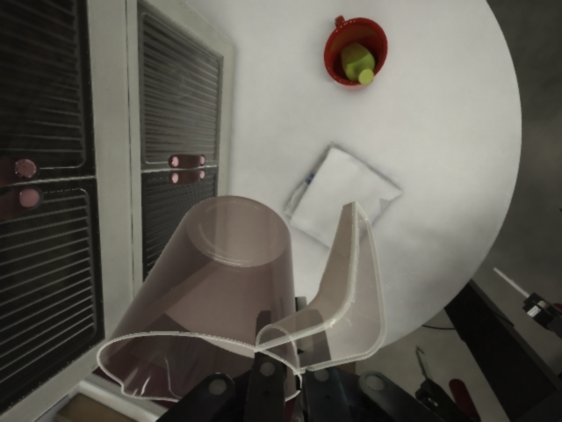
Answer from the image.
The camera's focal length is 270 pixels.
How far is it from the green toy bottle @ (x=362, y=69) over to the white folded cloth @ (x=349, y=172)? Best guess: 17.4 cm.
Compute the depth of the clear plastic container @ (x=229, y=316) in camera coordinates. It's 9.4 cm away.
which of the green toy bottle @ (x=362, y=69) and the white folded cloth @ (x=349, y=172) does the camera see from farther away I think the white folded cloth.
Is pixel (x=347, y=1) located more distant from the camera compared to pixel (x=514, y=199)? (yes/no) No.
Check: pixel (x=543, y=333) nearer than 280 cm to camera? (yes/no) Yes.
